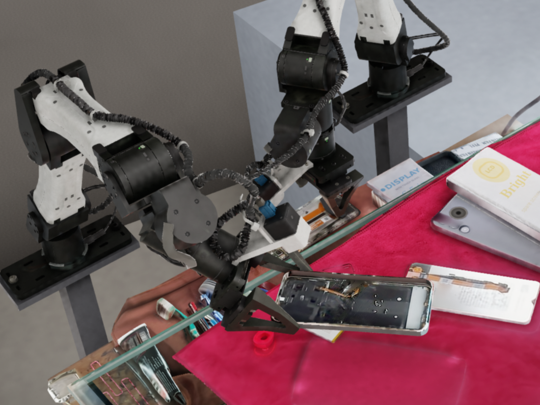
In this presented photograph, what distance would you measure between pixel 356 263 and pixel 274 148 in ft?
0.79

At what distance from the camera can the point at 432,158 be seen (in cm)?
216.0

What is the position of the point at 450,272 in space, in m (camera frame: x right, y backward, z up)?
(0.224, -1.696, -0.087)

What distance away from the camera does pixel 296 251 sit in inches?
63.36

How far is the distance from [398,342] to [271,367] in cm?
15.5

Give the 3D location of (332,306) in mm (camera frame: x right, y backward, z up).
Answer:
(72, -1581, -120)

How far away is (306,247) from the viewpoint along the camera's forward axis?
2054 mm

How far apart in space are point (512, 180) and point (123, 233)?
63.9 cm

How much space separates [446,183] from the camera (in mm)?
1795

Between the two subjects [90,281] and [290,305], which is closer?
[290,305]

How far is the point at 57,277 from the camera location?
2055 millimetres

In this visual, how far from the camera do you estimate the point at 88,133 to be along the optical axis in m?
1.59

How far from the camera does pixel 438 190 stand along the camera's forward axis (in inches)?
71.34

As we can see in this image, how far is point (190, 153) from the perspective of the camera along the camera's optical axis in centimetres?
154.3

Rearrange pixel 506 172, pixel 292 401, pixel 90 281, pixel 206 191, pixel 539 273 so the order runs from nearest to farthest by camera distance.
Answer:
pixel 292 401 → pixel 539 273 → pixel 506 172 → pixel 90 281 → pixel 206 191

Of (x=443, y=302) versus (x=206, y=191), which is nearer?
(x=443, y=302)

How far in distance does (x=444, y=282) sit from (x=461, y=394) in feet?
0.57
